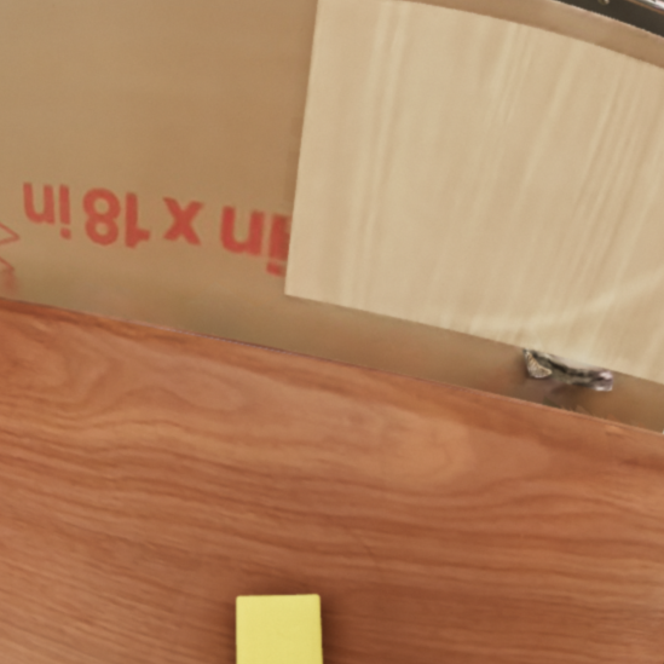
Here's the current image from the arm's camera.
Prompt: The cardboard backdrop located at (x=34, y=139) — depth?
Response: Approximately 27.5 centimeters.

Prompt: Which is further off, pixel (x=149, y=312) or the wooden veneer located at (x=524, y=131)?
Response: Pixel (x=149, y=312).

Prompt: If I drew a straight line from the cardboard backdrop located at (x=34, y=139) to the wooden veneer located at (x=524, y=131), how long would it be?
Response: Approximately 24.9 centimeters.

